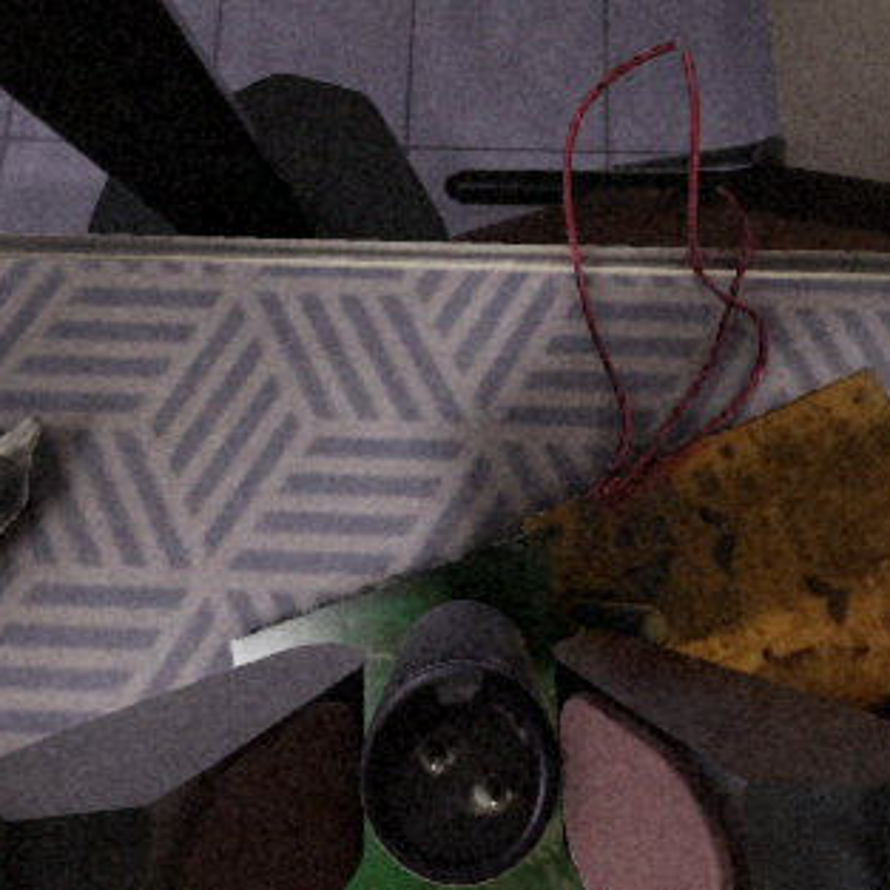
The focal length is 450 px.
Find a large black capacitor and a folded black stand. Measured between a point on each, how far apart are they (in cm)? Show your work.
Large black capacitor: at (439, 754), depth: about 7.3 cm
Folded black stand: at (501, 186), depth: about 41.4 cm
Difference in the image plane: about 26.2 cm
Depth difference = 41.4 - 7.3 = 34.1 cm
Distance = sqrt(difference in the image plane^2 + depth difference^2) = sqrt(26.2^2 + 34.1^2) = 43.0 cm
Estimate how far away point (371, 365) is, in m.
0.146
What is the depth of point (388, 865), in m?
0.121
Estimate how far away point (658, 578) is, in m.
0.132
